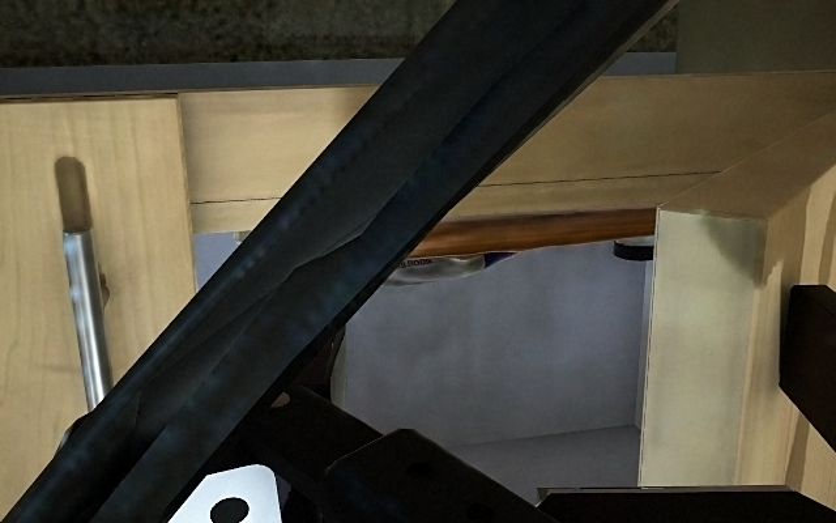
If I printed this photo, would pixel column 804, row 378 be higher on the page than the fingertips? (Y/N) N.
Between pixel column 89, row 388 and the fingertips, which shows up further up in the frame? The fingertips are further up in the frame.
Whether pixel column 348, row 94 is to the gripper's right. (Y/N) N
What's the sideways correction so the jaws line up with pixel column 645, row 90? 9.6 cm right to line up with pixel column 645, row 90.
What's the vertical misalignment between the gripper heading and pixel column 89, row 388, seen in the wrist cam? A correction of 11.0 cm down.
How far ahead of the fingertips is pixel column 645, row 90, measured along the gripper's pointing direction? Close to 26.7 cm.
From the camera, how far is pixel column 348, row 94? About 38.8 cm.
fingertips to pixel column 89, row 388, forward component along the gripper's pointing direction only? 15.4 cm ahead.
